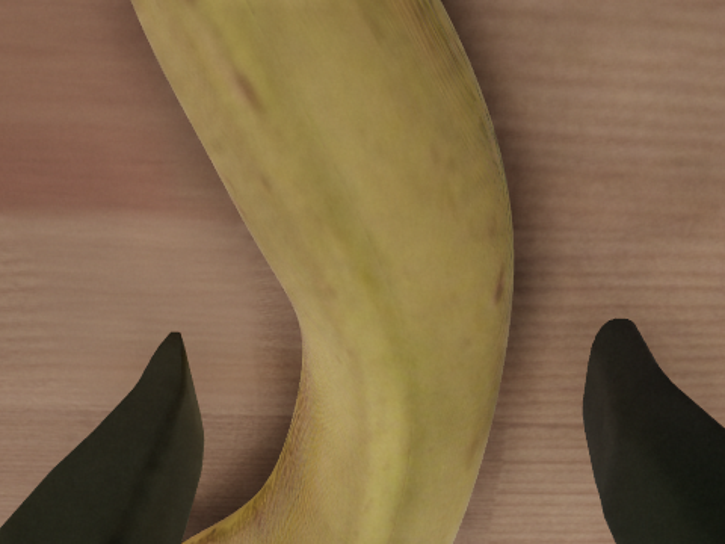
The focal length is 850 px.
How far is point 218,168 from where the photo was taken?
0.11 metres

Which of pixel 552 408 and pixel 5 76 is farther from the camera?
pixel 552 408

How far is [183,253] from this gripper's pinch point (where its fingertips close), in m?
0.04

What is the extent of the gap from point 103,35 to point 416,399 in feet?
0.23

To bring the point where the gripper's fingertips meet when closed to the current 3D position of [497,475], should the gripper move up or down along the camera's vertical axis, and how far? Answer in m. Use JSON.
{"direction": "down", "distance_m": 0.025}

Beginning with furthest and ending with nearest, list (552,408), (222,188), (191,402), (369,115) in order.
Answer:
(552,408) → (222,188) → (191,402) → (369,115)

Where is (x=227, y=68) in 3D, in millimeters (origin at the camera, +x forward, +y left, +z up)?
(96, 15, 23)

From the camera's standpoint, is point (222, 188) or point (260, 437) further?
point (260, 437)

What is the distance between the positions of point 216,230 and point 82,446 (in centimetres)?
5.1

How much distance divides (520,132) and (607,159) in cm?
1.6

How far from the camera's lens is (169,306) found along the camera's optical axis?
15.7cm

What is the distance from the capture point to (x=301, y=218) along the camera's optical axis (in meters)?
0.10

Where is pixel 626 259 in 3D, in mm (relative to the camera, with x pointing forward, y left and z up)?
(150, -47, 2)

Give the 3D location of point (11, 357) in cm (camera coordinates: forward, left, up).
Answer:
(16.3, 6.7, -1.6)

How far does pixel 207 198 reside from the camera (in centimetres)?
14.4

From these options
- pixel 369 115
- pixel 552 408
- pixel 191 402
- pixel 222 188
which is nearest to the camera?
pixel 369 115

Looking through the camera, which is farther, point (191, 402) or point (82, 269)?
point (82, 269)

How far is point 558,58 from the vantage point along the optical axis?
13.0 centimetres

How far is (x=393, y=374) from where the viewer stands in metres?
0.12

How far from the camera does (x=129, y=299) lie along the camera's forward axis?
0.512 ft

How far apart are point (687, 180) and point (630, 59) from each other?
24 millimetres

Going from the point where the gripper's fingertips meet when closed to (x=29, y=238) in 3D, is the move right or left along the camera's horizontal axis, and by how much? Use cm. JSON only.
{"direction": "left", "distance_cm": 6.3}

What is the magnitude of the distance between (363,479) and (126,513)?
0.135 ft

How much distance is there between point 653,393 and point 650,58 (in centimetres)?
5.2

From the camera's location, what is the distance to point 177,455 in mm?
115

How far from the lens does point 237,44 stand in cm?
9.4

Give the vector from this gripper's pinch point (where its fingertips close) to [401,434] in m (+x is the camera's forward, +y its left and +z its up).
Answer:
(-0.011, -0.001, -0.006)
